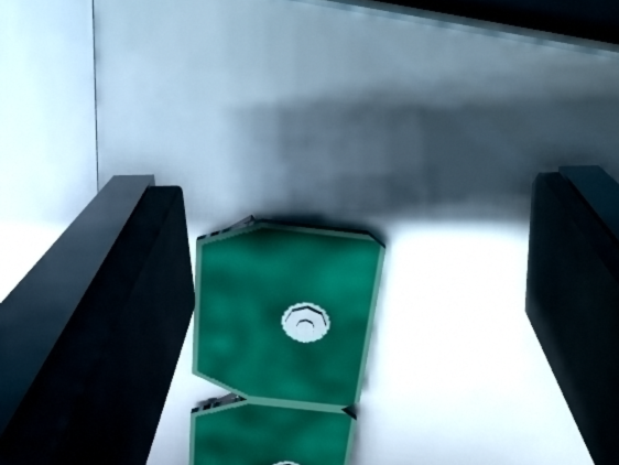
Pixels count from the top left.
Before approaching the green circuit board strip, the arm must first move 0.9 centimeters to the left and 1.2 centimeters down.
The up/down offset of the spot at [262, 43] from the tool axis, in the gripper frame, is 1.8 centimeters up.
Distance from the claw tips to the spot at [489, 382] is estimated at 4.1 centimeters.
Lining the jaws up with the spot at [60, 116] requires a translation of 3.5 centimeters to the left and 0.9 centimeters up.
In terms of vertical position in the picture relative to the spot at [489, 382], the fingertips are further up.
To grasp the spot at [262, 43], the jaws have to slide left.
